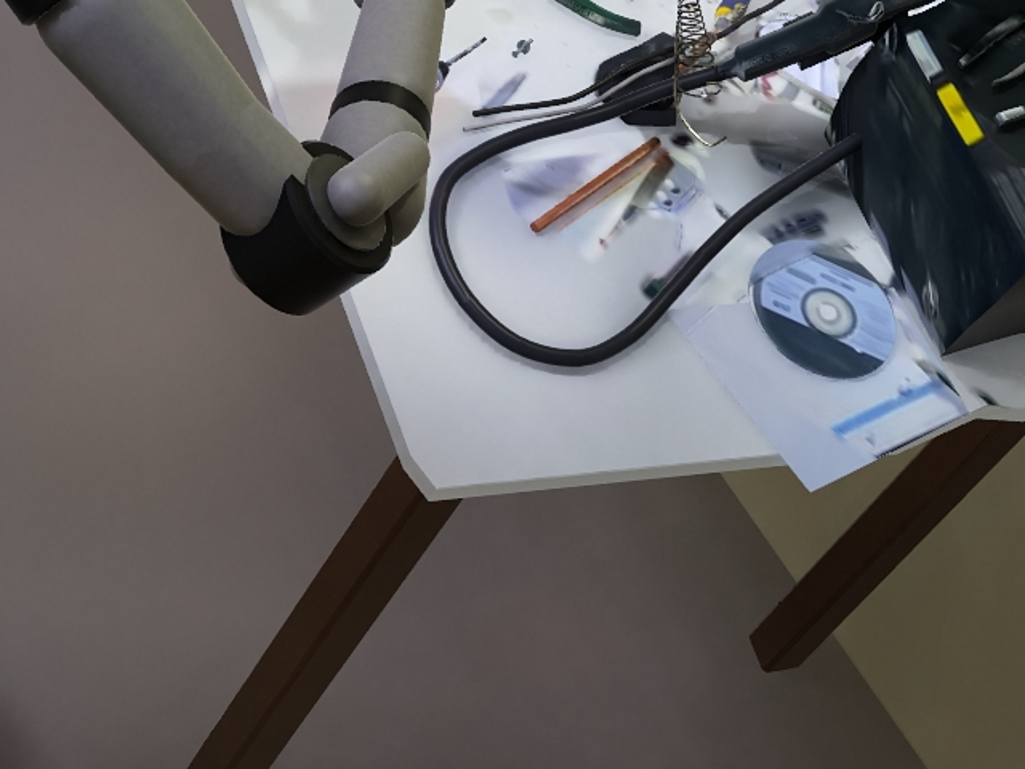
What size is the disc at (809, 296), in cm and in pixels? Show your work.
True span ≈ 12.1 cm
Endpoints: (764, 251), (879, 366)
Apparent span = √((879 − 764)² + (366 − 251)²) = 163 px
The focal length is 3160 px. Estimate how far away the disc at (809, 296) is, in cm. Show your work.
Distance from the camera = focal length × true span / apparent span = 3160 × 12.1 / 163 = 234.6 cm
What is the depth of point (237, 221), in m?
1.831
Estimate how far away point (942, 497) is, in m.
2.808
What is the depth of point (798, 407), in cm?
228.9
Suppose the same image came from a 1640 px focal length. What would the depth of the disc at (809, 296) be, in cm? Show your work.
Distance from the camera = focal length × true span / apparent span = 1640 × 12.1 / 163 = 121.7 cm
